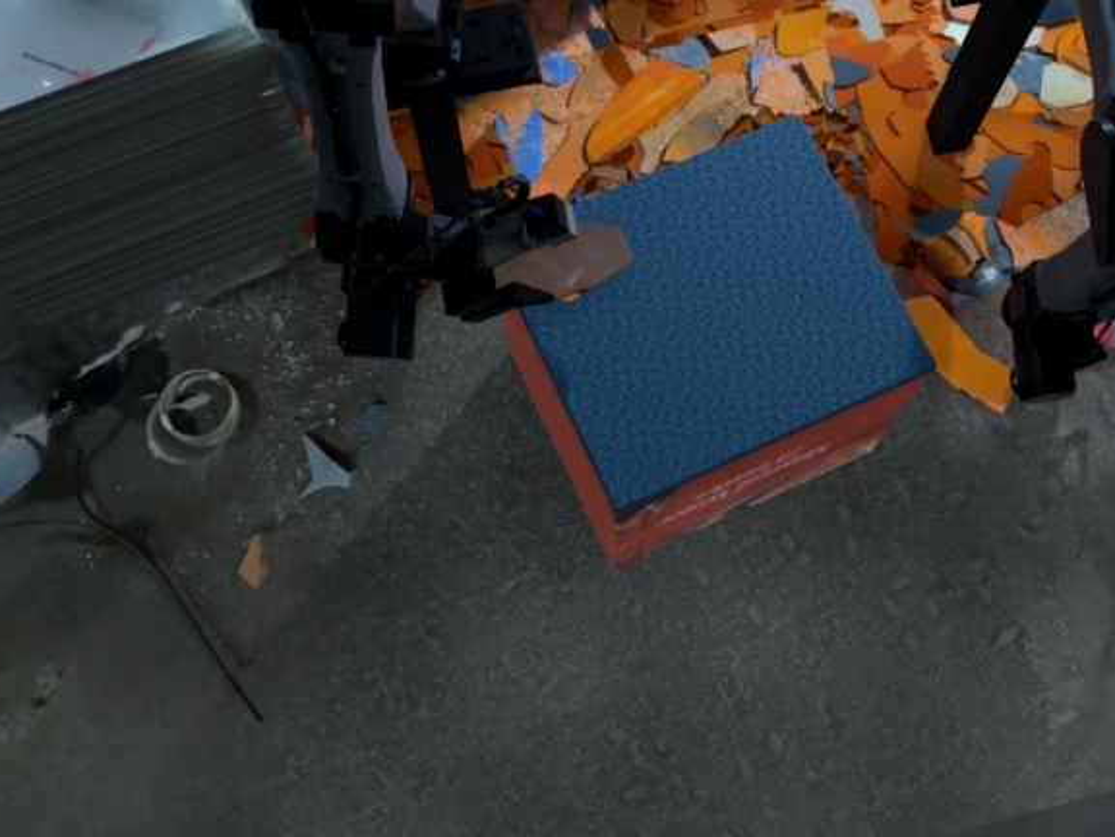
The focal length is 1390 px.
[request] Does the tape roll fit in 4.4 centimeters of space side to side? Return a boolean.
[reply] False
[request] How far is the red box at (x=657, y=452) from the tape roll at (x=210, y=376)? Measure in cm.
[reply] 61 centimeters
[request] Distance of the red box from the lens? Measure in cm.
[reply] 131 centimeters
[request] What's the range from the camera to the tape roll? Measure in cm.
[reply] 161 centimeters
